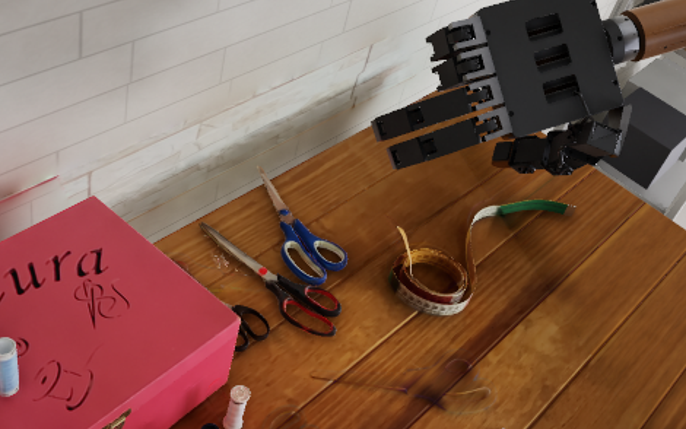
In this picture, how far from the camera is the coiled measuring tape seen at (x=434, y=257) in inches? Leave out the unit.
41.8
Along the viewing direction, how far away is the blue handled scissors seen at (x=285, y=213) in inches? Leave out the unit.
41.9
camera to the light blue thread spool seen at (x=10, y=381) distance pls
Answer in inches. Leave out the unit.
27.2
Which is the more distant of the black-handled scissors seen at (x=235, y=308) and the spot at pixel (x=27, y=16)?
black-handled scissors seen at (x=235, y=308)
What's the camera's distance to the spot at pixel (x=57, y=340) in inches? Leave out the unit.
29.5
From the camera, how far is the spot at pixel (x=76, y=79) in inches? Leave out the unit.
34.6
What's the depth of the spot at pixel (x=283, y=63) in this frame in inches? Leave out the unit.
45.5
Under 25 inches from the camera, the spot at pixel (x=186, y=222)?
No
